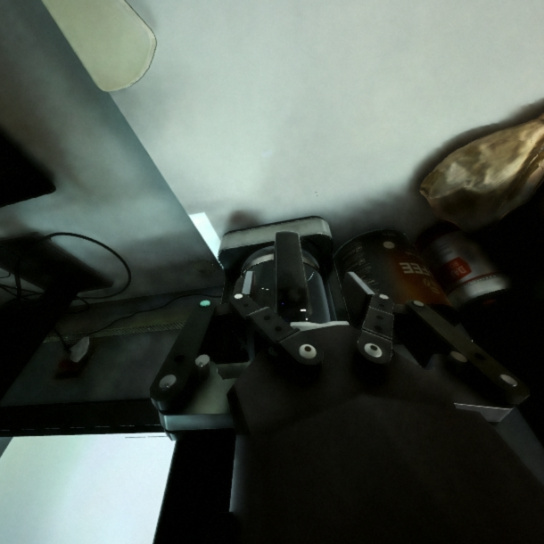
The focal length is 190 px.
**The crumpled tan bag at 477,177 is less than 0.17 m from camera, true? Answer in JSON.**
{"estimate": false}

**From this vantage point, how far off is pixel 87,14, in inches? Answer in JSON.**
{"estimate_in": 6.5}

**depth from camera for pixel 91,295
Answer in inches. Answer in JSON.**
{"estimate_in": 30.1}

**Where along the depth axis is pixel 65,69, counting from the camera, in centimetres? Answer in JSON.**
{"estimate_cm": 29.1}

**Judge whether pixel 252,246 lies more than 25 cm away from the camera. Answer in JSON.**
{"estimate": true}

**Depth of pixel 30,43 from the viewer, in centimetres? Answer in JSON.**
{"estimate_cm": 27.3}

